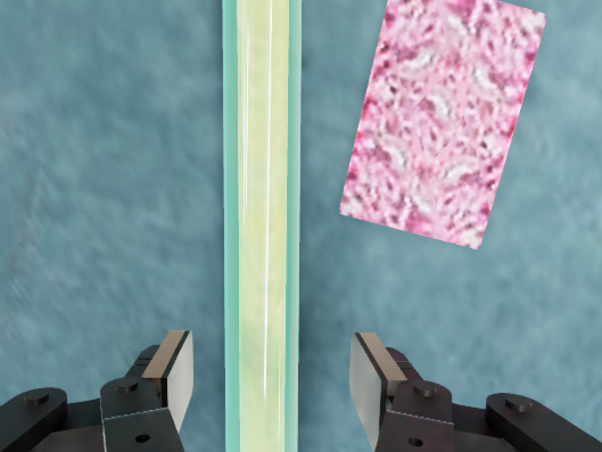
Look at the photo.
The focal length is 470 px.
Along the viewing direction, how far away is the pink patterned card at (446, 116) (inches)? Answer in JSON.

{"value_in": 7.1}

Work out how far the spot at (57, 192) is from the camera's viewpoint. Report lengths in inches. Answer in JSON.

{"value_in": 6.8}

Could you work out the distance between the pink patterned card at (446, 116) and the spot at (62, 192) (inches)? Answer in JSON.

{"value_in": 5.8}

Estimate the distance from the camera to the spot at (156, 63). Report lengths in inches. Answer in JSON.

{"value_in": 6.7}

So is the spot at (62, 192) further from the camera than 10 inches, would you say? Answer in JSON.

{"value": false}

